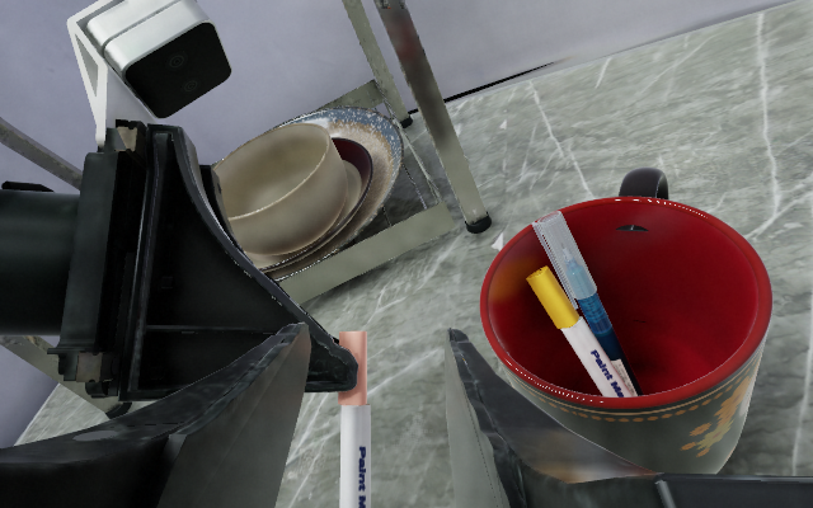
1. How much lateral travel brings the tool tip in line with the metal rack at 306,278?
left: 0.088 metres
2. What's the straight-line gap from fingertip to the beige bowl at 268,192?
0.420 metres
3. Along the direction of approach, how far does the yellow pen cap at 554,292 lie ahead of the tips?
0.062 metres
